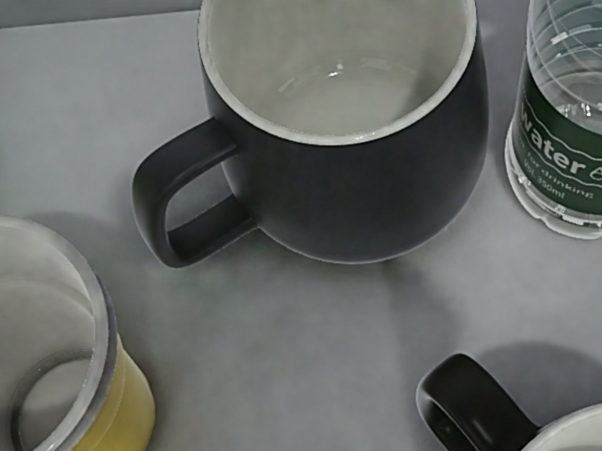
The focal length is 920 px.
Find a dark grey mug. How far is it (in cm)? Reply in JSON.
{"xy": [344, 118], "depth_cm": 34.5}
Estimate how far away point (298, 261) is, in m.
0.332
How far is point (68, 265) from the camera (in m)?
0.245
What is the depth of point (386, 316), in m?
0.324
